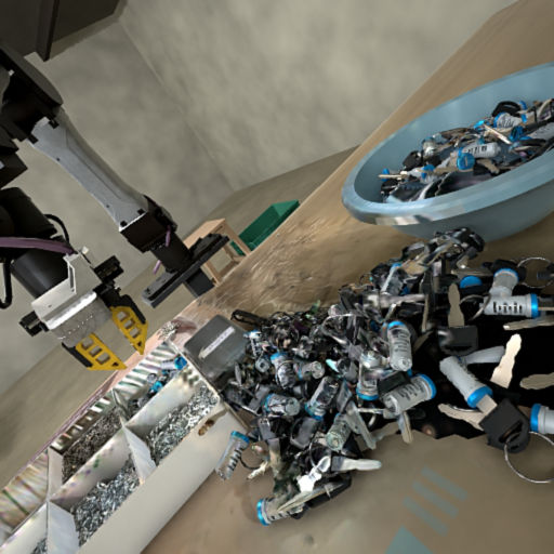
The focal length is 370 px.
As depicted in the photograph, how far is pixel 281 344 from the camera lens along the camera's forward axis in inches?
12.46

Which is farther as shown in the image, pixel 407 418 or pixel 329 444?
pixel 329 444

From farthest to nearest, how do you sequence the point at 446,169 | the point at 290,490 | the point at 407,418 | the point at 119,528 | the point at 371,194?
1. the point at 371,194
2. the point at 446,169
3. the point at 119,528
4. the point at 290,490
5. the point at 407,418

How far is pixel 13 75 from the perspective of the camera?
1.634 ft

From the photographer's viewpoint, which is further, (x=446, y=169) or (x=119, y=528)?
(x=446, y=169)

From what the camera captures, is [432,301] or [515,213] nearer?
[432,301]

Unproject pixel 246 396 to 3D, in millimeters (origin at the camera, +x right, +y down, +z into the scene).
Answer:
(-26, 101, 310)

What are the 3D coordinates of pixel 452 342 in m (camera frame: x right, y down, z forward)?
(0.112, 0.042, 0.234)

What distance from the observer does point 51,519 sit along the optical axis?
12.04 inches

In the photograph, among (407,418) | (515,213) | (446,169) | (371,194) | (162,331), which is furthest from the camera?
(162,331)

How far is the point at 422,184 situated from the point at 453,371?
218 millimetres

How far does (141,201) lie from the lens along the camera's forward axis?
2.151ft

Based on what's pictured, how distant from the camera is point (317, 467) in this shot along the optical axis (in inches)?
9.05

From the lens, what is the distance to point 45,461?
398 mm

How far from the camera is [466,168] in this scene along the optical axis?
32.6 cm

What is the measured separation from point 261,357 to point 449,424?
0.505 feet

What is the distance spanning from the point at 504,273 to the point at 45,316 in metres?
0.339

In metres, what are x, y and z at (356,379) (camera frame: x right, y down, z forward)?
(0.057, 0.073, 0.262)

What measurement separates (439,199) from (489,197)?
0.035 meters

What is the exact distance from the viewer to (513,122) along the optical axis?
34.3 centimetres

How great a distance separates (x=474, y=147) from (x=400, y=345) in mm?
217

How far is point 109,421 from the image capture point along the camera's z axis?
0.405m

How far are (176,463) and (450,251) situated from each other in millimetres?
276
